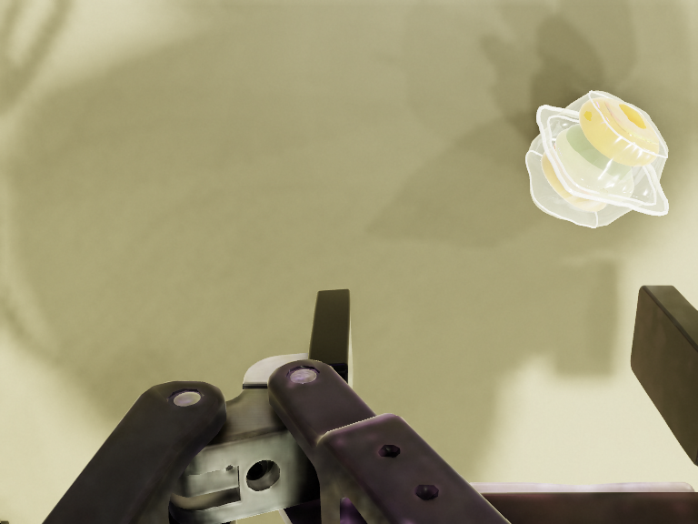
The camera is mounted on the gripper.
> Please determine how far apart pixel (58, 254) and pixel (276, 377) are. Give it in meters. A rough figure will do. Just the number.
0.16
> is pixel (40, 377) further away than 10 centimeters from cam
yes
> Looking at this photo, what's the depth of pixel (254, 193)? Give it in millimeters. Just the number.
240
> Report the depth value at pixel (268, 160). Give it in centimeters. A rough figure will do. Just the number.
24
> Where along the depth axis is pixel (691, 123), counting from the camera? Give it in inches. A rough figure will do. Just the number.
9
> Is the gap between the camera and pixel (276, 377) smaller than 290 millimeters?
yes
